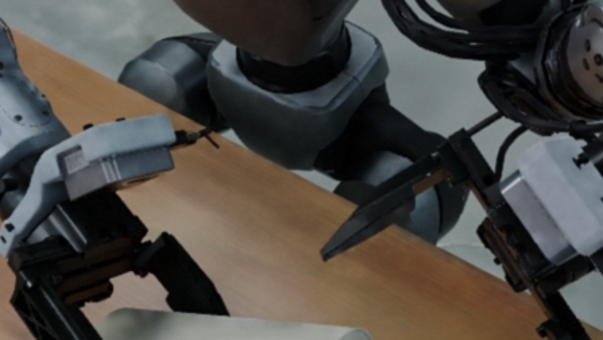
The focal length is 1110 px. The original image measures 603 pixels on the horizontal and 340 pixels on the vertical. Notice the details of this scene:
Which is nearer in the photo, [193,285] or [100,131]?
[100,131]

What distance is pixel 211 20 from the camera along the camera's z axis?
81.7 cm

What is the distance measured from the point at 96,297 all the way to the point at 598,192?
0.905 ft

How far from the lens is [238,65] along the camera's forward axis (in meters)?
0.915

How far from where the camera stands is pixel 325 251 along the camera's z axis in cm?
53.0

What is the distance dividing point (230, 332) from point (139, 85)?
498mm

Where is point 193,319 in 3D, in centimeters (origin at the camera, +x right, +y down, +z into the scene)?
(-5.3, 7.4, 54.8)

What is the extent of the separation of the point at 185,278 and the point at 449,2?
219mm

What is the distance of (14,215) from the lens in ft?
1.854

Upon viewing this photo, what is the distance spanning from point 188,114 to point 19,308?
446 mm

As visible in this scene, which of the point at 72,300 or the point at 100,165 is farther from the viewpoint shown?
the point at 72,300

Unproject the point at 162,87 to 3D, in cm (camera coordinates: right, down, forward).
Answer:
(-12.1, -7.2, 97.0)

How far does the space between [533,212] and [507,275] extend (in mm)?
102

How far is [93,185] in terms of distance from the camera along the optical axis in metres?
0.529

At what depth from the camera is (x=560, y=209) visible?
1.458 feet

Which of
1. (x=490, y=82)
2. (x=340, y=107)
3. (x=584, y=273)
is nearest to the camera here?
(x=584, y=273)

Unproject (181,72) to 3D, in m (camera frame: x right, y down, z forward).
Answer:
(-0.105, -0.085, 0.971)

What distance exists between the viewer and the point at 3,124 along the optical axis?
58.3cm

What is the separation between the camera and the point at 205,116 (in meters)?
0.988

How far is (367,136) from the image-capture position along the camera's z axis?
0.914 metres

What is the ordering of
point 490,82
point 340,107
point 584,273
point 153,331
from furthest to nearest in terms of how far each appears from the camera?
point 340,107 → point 490,82 → point 153,331 → point 584,273

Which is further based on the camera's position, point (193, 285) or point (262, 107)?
point (262, 107)

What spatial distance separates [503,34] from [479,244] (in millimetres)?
1088
